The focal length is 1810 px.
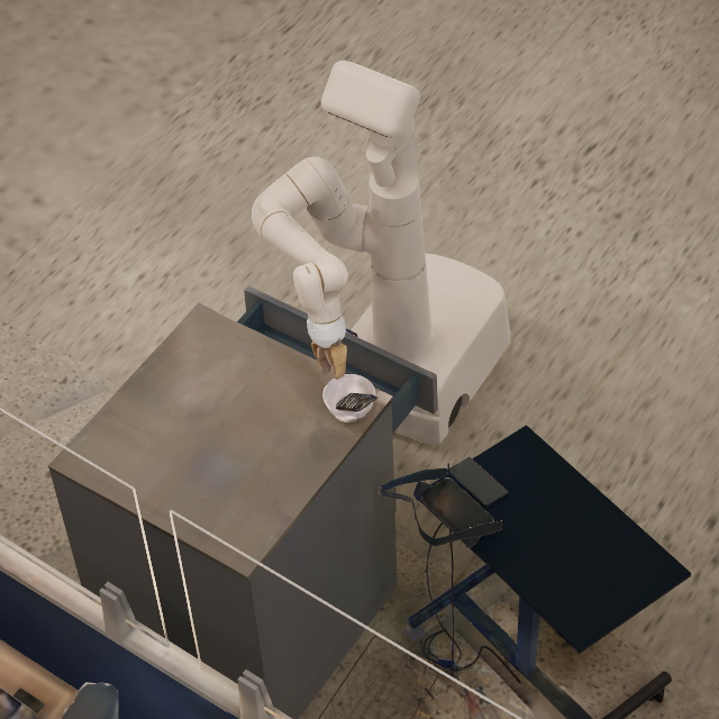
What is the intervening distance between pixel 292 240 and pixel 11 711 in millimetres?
1311

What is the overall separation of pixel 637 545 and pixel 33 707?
150.6 centimetres

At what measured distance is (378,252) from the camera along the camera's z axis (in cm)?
499.5

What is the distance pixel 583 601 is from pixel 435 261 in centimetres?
155.9

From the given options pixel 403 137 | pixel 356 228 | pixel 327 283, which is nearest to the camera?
pixel 327 283

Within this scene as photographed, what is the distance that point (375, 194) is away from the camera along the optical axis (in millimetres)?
4830

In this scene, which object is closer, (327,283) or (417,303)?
(327,283)

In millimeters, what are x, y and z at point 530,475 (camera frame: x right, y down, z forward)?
(436, 296, 4606)

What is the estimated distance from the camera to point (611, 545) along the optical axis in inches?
175.63

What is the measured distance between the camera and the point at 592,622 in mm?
4320

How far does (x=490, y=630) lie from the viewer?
196.74 inches

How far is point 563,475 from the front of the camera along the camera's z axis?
4.60 m

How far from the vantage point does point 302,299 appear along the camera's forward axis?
4.35m

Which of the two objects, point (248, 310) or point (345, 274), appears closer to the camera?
point (345, 274)

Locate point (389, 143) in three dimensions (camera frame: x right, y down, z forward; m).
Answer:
(0.077, -0.557, 4.662)

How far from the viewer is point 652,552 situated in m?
4.44

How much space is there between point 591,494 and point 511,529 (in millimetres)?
230

